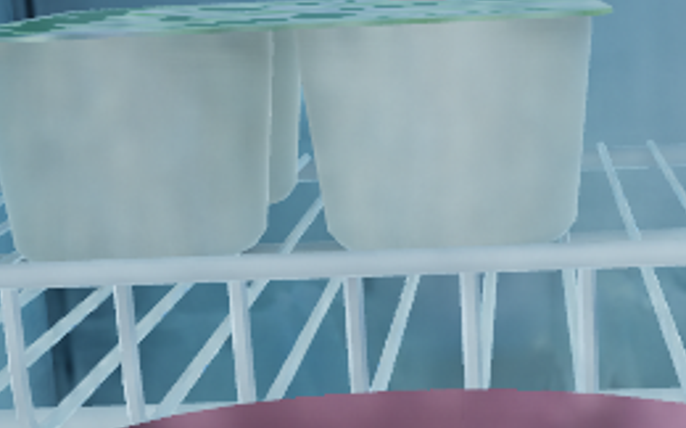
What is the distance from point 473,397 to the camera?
11.7 cm

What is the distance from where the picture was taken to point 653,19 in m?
0.60

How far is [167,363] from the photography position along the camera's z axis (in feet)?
2.12

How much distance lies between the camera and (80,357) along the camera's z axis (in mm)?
650

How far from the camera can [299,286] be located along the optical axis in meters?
0.63

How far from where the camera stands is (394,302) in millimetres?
631

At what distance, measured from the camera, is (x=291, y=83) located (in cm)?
38.5

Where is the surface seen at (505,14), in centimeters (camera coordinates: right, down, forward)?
(3.0, -3.7, 29.4)

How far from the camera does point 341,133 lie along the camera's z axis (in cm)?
31.1

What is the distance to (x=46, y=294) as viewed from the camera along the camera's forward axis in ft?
2.12

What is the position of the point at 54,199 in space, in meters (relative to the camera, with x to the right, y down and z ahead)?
(-0.056, -0.003, 0.312)

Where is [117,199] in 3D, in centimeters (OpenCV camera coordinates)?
(-4.4, -0.3, 30.9)
